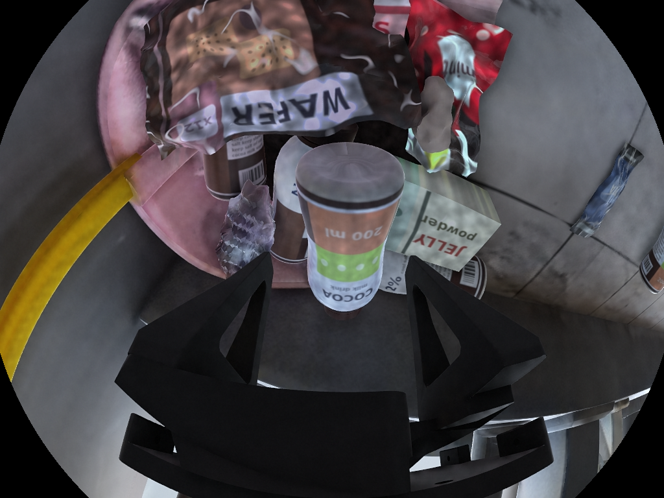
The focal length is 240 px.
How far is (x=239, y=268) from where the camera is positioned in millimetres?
193

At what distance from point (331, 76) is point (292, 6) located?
0.143 ft

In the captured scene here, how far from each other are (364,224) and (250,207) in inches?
3.58

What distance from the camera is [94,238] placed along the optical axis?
13.3cm

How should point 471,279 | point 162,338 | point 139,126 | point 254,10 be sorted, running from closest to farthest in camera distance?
point 162,338
point 254,10
point 139,126
point 471,279

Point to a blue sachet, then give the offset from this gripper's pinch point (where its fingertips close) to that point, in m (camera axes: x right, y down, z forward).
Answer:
[587, 226], offset (0.250, -0.029, 0.019)

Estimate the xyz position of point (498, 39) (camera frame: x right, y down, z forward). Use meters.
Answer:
(0.096, -0.121, 0.075)

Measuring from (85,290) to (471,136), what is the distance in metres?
0.32

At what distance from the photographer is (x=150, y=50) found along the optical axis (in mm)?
69

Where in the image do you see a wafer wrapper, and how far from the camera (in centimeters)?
[209, 47], 8.0 centimeters

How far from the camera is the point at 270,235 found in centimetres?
16.7

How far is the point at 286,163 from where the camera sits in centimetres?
14.4

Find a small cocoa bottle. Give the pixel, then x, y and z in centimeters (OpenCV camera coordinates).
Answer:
[338,261], at (0.4, 0.7, 12.9)

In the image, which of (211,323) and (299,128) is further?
(299,128)

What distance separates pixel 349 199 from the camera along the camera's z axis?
9.5 centimetres

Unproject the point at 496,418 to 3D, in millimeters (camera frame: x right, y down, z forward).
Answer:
(159, 164, 152)

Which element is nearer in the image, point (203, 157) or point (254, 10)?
point (254, 10)

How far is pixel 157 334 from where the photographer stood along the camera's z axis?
0.05 metres

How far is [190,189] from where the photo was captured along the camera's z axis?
0.20 m

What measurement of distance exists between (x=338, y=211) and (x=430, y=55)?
0.11 meters
